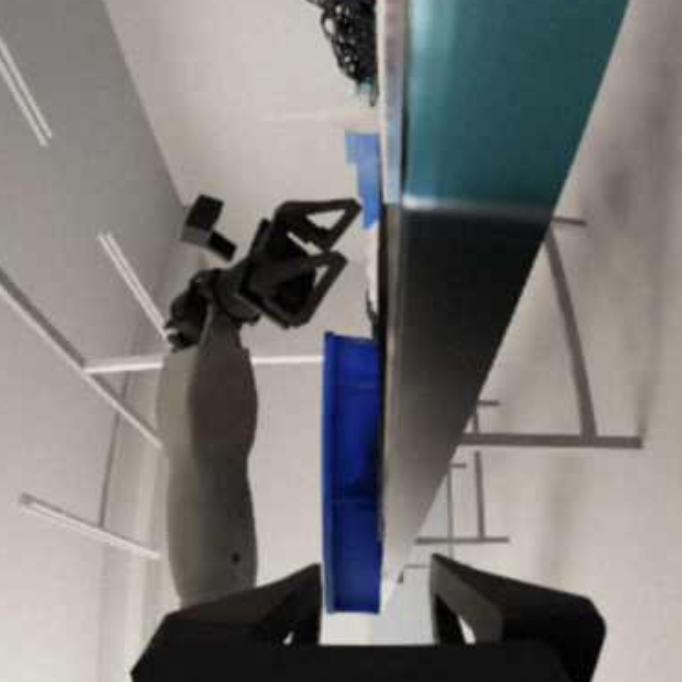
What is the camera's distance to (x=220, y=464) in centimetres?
49.7

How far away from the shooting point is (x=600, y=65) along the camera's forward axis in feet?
0.19

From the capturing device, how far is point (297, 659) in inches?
2.51

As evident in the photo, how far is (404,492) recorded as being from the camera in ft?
0.83

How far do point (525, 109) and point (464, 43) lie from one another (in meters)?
0.01

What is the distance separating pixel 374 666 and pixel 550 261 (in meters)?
1.79

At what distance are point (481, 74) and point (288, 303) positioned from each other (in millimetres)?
383

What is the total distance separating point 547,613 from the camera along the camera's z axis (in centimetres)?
6.6

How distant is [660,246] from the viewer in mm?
1206

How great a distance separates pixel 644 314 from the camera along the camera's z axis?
1304 mm

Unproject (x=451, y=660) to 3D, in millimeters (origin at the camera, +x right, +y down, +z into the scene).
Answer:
(17, 48, 62)

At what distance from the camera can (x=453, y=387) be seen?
14.9 centimetres

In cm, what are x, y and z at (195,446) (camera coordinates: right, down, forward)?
(-14.9, 10.2, 48.2)

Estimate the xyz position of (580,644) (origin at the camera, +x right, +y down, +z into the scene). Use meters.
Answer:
(0.042, 0.050, 0.066)

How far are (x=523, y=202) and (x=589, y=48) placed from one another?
33 millimetres

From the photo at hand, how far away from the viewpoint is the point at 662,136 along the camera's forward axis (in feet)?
3.79

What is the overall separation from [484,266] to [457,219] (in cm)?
1.5

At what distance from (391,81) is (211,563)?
49.7 cm
